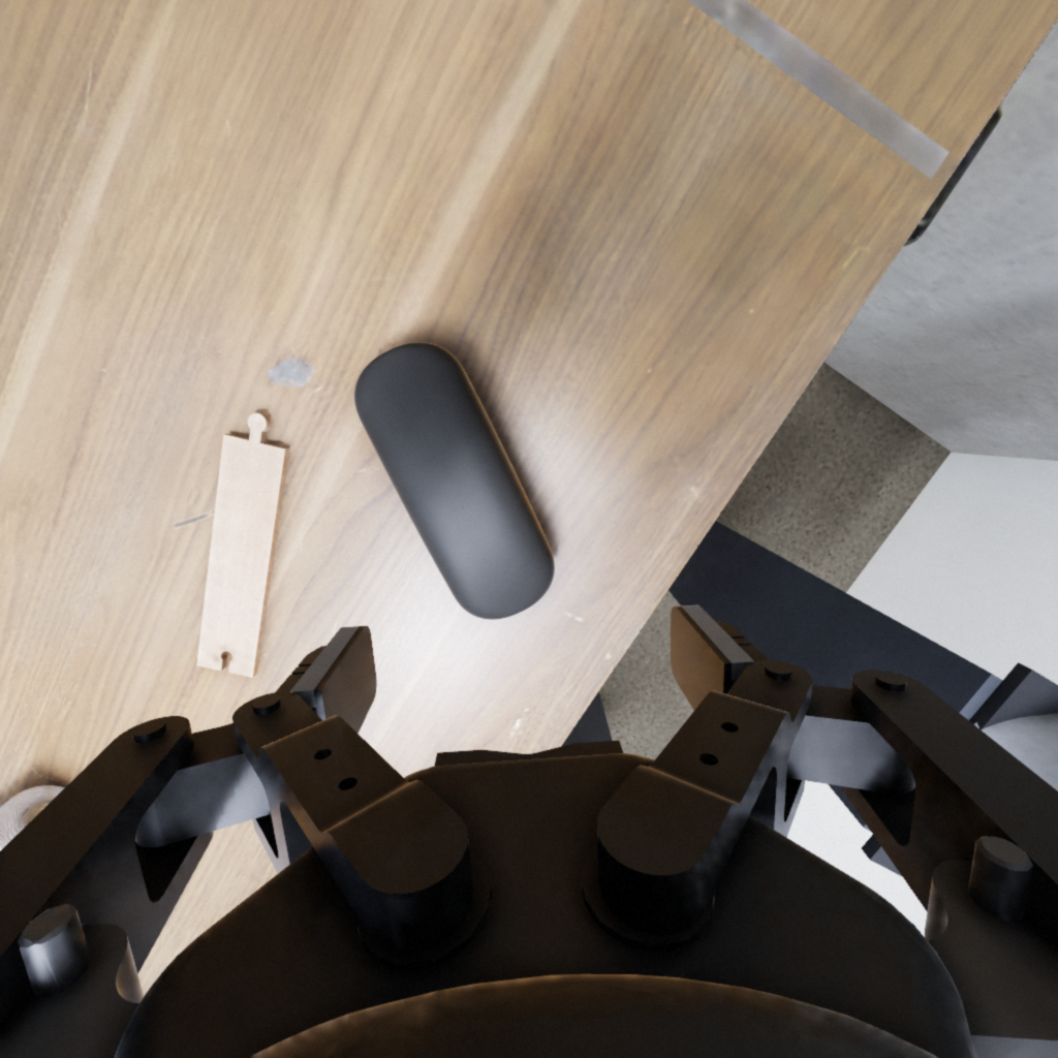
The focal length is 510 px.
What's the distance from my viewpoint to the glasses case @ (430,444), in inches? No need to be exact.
11 inches
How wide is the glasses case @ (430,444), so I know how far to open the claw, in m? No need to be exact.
0.06 meters
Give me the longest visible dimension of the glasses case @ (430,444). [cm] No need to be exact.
16 centimeters
